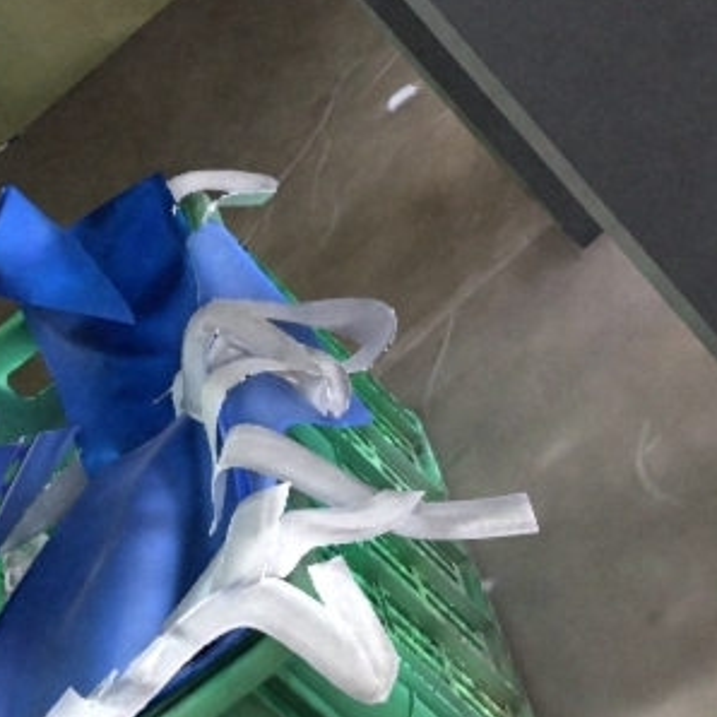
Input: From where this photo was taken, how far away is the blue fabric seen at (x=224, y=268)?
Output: 1.37 m
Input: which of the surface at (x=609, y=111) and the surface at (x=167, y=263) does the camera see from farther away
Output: the surface at (x=167, y=263)
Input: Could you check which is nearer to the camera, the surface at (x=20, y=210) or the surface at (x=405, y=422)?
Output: the surface at (x=20, y=210)
